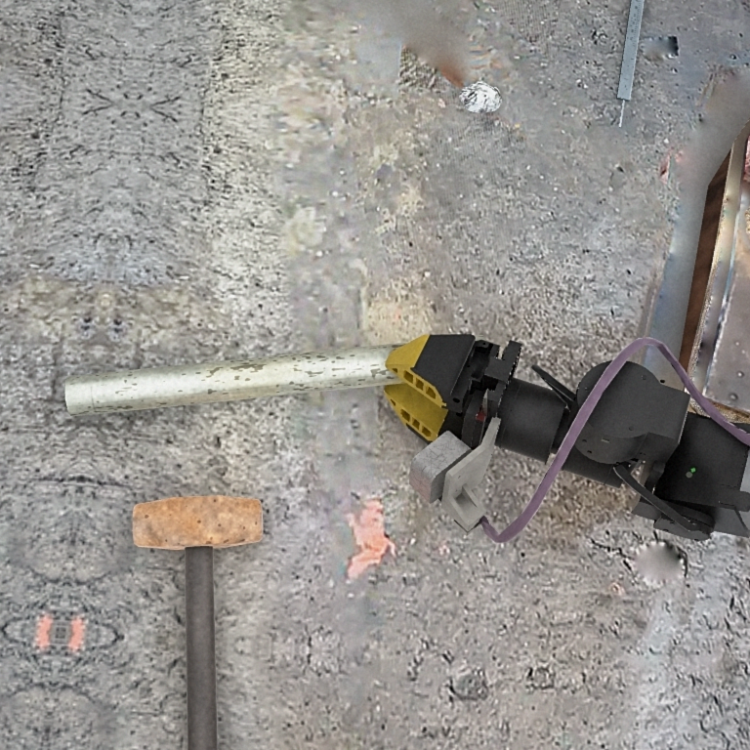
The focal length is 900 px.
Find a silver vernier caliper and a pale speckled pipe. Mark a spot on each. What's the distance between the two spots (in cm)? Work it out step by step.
Silver vernier caliper: pixel (624, 84), depth ≈ 89.0 cm
Pale speckled pipe: pixel (129, 397), depth ≈ 73.9 cm
Difference in the image plane ≈ 55.8 cm
Depth difference = 89.0 - 73.9 = 15.1 cm
Straight-line distance = √(difference in the image plane² + depth difference²) = √(55.8² + 15.1²) = 57.8 cm
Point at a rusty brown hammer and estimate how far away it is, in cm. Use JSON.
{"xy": [194, 516], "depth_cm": 70.6}
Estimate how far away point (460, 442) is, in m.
0.670
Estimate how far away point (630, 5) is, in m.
0.922
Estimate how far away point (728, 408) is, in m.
0.732
